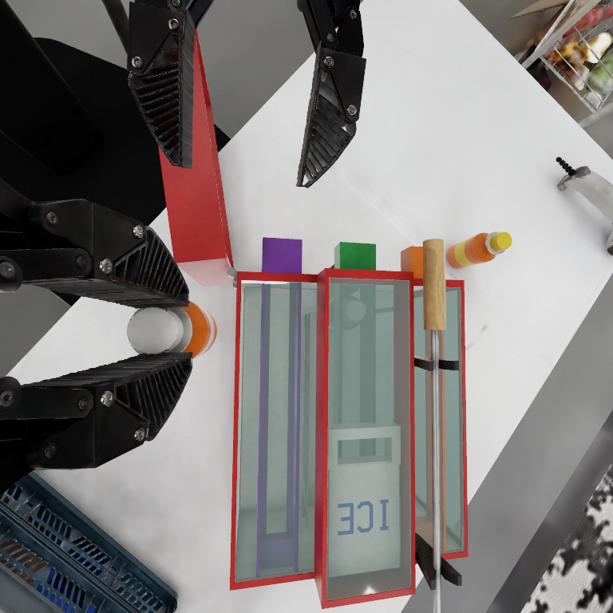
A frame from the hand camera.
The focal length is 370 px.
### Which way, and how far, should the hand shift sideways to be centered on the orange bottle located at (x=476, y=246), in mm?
262 millimetres right, roughly.

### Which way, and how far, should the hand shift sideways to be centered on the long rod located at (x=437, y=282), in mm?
169 millimetres right, roughly.

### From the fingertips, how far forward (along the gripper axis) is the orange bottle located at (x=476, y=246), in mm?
Around 319 millimetres forward.

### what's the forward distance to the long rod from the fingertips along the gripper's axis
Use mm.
Estimated 144 millimetres.

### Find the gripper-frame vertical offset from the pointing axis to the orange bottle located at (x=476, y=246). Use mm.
Looks like 108 millimetres up.

